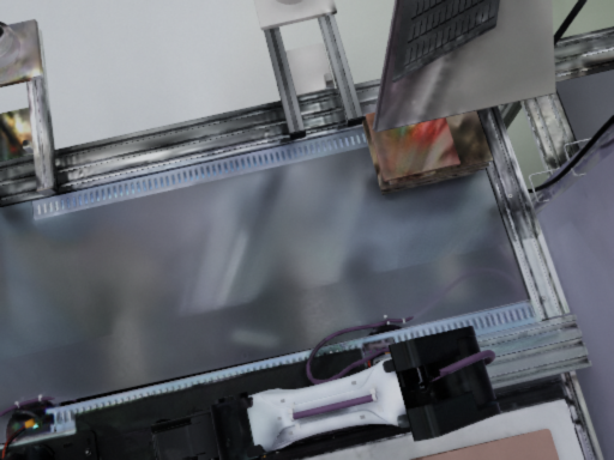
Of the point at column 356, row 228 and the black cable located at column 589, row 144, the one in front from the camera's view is the black cable located at column 589, row 144.
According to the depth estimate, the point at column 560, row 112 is 1101 millimeters from the camera.
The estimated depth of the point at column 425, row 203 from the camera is 1056 millimeters.
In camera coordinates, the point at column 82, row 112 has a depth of 1996 millimeters.
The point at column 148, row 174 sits 1097 millimeters from the camera.
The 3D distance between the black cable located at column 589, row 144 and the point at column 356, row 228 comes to 399 millimeters.
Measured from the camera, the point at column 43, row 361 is 1007 millimeters away.
